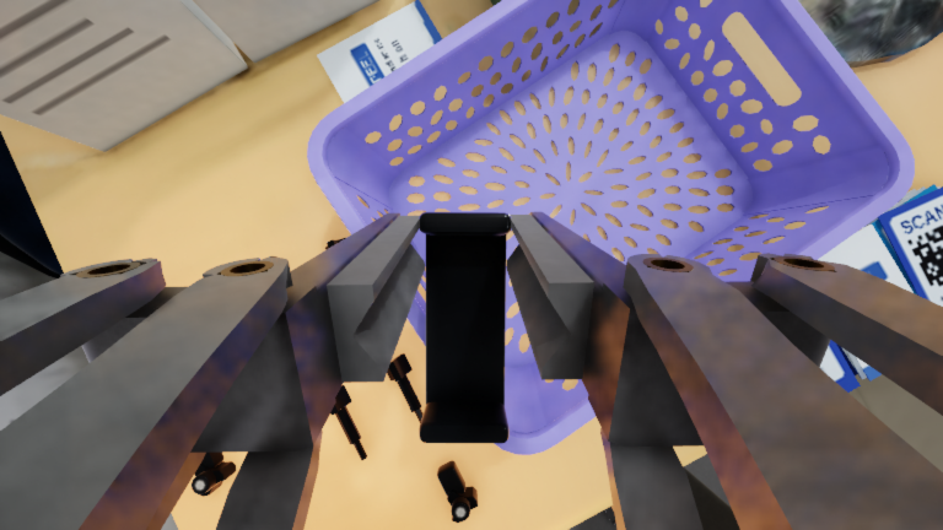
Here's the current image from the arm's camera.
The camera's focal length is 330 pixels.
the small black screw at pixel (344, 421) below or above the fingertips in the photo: Below.
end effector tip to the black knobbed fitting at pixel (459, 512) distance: 6.6 inches.
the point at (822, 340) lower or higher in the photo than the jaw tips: Lower.
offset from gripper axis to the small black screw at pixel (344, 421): Left 2.9 inches, down 4.9 inches.
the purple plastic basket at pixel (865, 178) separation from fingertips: 8.1 inches.
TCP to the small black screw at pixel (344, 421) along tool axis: 1.9 inches.
